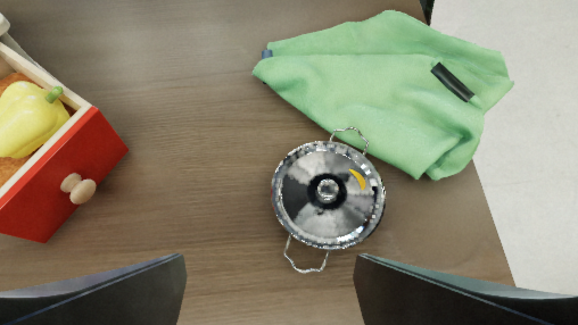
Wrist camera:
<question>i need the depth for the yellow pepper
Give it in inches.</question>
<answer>Looks like 10.6 inches.</answer>
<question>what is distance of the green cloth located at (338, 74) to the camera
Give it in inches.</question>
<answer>Around 15.3 inches.</answer>
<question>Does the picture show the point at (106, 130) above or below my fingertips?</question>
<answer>In the picture, the point at (106, 130) is above the fingertips.</answer>
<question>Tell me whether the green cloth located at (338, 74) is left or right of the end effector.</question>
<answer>That's right.</answer>
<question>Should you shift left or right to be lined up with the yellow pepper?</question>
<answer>For the yellow pepper, it's left.</answer>
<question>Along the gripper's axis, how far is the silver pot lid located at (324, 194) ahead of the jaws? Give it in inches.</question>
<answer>It's 6.3 inches.</answer>
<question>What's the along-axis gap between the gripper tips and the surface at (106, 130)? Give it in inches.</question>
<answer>7.6 inches in the pointing direction.</answer>
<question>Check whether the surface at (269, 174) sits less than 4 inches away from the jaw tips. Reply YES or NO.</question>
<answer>NO</answer>
